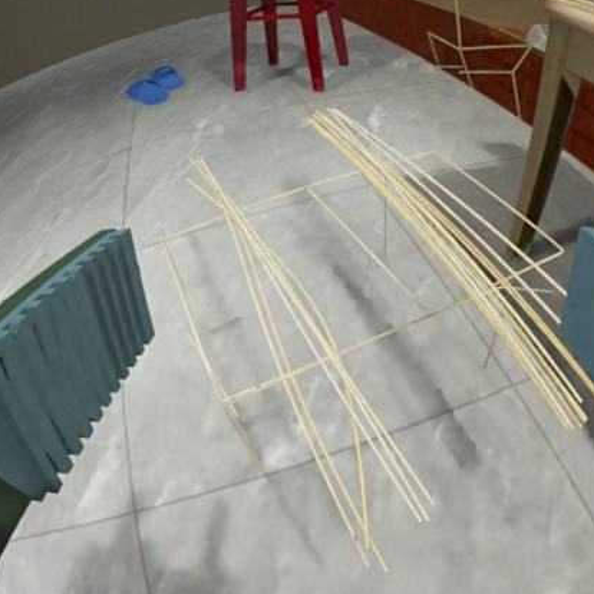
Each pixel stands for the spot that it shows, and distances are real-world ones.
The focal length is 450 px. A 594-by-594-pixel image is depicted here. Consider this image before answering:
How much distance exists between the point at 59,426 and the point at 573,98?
0.664 meters

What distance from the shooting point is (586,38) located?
0.405 metres

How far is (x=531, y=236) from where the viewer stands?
66.8 cm

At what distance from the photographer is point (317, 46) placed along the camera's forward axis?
1.216 m

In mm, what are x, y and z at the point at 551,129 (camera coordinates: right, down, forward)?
(343, -239, 529)

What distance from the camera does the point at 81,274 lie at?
0.220ft

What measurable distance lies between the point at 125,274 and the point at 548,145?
0.637 m

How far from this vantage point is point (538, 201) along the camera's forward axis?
0.618 m

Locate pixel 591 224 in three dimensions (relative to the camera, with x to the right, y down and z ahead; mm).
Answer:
(55, -15, 72)

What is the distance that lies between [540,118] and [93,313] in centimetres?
65.0

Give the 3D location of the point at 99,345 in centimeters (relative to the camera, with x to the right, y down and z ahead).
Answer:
(-3.4, 0.8, 7.2)

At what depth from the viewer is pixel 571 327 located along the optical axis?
0.076m

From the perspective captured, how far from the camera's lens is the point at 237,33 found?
125.3 cm

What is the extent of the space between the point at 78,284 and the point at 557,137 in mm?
656

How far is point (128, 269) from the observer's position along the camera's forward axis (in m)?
0.083

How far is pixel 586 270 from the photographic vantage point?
2.77 inches
